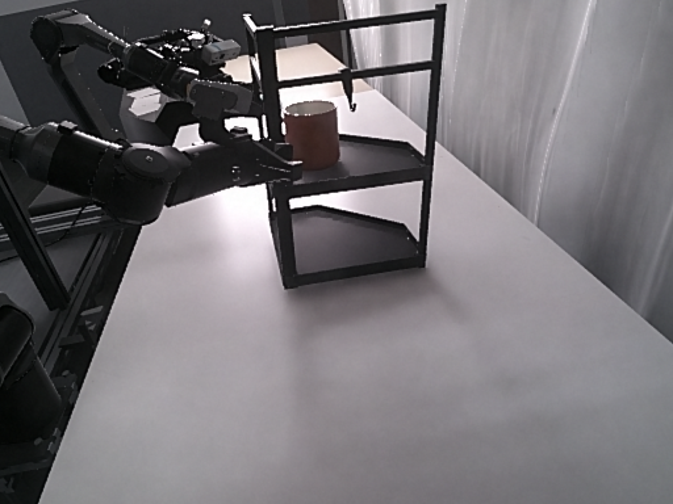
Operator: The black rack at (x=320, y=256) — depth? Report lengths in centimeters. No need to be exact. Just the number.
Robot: 76
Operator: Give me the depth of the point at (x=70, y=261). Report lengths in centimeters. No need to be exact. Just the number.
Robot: 90
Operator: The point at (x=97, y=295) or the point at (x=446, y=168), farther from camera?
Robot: point at (x=97, y=295)
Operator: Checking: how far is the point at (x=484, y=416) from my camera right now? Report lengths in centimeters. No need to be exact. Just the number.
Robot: 53
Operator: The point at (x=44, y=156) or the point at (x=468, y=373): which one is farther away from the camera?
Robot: point at (x=468, y=373)
